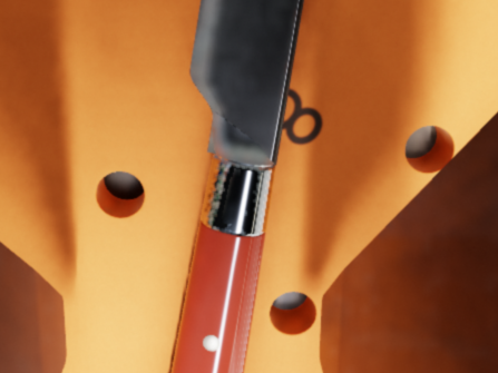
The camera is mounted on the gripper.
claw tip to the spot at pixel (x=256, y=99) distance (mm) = 38
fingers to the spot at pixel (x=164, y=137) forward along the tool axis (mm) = 16
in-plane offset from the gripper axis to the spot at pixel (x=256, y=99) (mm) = right: 11, up: 35
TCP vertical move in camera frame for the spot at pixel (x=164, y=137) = up
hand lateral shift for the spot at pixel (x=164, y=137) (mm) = left: 5
